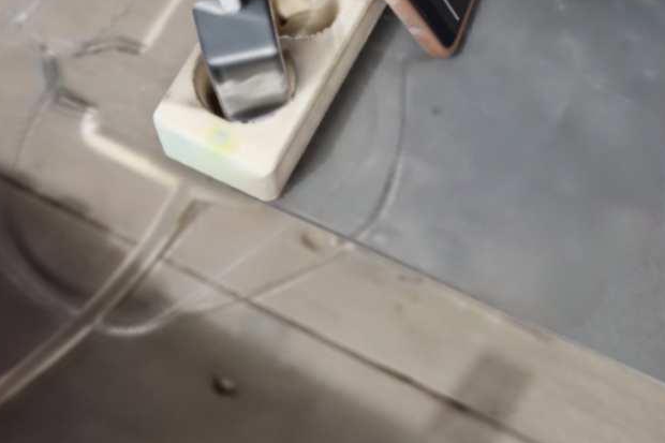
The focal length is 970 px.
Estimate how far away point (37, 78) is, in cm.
43.5
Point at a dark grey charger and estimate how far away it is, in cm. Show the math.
Position in the image: (246, 61)
Edges: (202, 55), (277, 37)
Span in the image = sqrt((277 - 202)^2 + (55 - 37)^2) = 77 px
Physical span: about 2.8 cm
Distance = focal length * physical span / span in the image = 970 * 2.8 / 77 = 35.3 cm
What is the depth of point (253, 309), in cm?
40.4
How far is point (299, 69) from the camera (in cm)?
40.4
